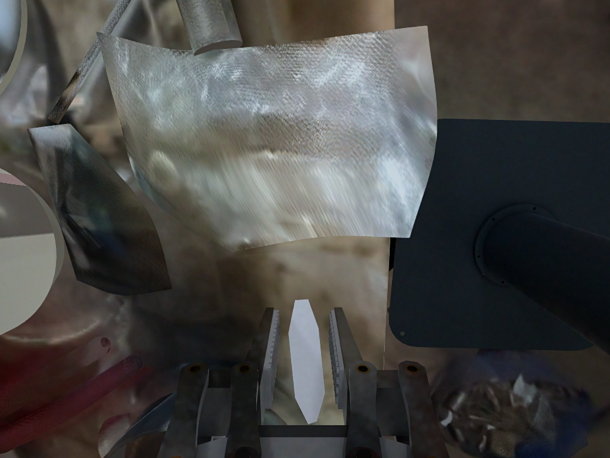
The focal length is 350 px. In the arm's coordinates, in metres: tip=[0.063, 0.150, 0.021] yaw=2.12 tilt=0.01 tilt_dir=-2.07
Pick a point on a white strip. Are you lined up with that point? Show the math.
White strip: at (303, 359)
Going straight down, the gripper lands at: (304, 317)
Offset right in the image ≈ -0.001 m
Offset up in the image ≈ -0.030 m
Image right, in the arm's axes = (cos(yaw), sin(yaw)) = (cos(2.12), sin(2.12)) = (-0.522, 0.853)
Image up, in the arm's axes = (-sin(yaw), cos(yaw)) = (-0.853, -0.522)
Move = offset right · image right + offset up · image up = -0.001 · (-0.522, 0.853) + (-0.030) · (-0.853, -0.522) = (0.026, 0.015) m
New position = tip + move = (0.063, 0.150) + (0.026, 0.015) = (0.089, 0.165) m
Length of the move = √(0.026² + 0.015²) = 0.030 m
Lined up (within 0.02 m)? 0.030 ≥ 0.02, so no
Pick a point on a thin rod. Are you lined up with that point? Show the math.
Thin rod: at (68, 99)
Going straight down, the gripper lands at: (304, 317)
Offset right in the image ≈ -0.123 m
Offset up in the image ≈ 0.126 m
Image right, in the arm's axes = (cos(yaw), sin(yaw)) = (cos(2.12), sin(2.12)) = (-0.522, 0.853)
Image up, in the arm's axes = (-sin(yaw), cos(yaw)) = (-0.853, -0.522)
Move = offset right · image right + offset up · image up = -0.123 · (-0.522, 0.853) + 0.126 · (-0.853, -0.522) = (-0.043, -0.171) m
New position = tip + move = (0.063, 0.150) + (-0.043, -0.171) = (0.020, -0.021) m
Length of the move = √((-0.043)² + (-0.171)²) = 0.176 m
Lined up (within 0.02 m)? 0.176 ≥ 0.02, so no
